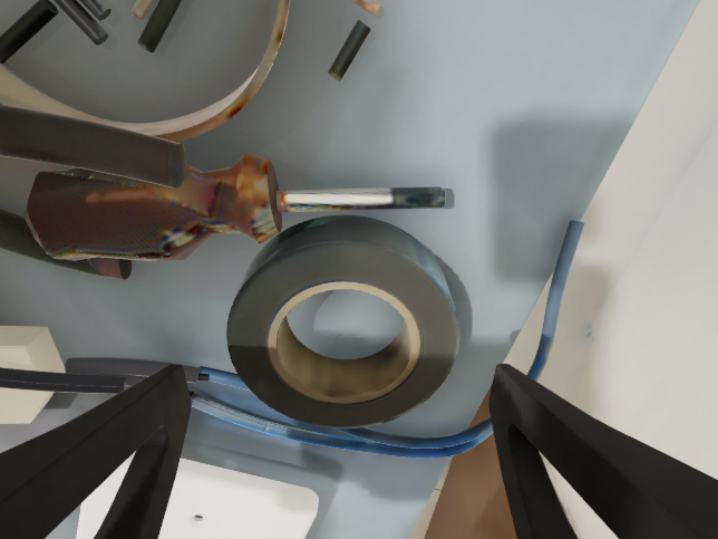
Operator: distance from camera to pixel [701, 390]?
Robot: 31.1 centimetres
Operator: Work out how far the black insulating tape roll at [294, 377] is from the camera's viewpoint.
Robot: 13.3 centimetres
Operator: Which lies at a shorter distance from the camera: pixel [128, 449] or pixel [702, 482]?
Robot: Pixel [702, 482]
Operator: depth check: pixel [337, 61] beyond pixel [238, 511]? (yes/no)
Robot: No
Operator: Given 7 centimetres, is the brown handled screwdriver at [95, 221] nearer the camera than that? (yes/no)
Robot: No
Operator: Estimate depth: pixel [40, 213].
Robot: 10.4 centimetres
